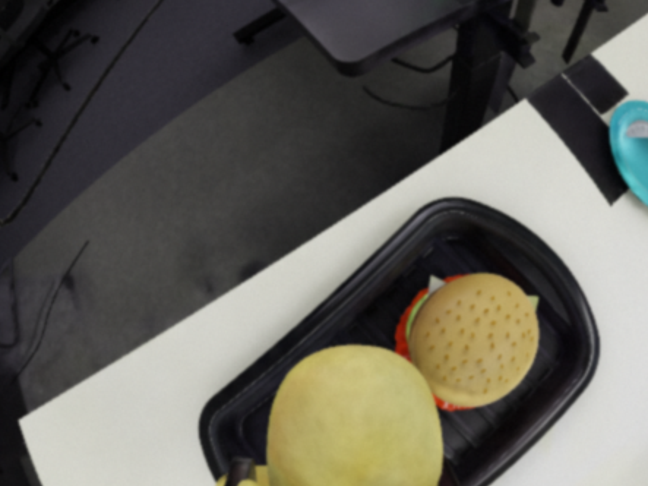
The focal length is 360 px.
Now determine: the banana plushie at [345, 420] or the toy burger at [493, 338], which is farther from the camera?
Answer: the toy burger
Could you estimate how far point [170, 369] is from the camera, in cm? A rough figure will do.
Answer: 25 cm
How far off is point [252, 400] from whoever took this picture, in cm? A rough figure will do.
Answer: 22 cm
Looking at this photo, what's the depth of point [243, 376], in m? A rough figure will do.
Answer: 0.21 m
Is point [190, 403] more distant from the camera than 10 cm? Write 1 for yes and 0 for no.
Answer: 1
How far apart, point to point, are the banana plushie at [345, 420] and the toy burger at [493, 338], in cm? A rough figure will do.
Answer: 10 cm
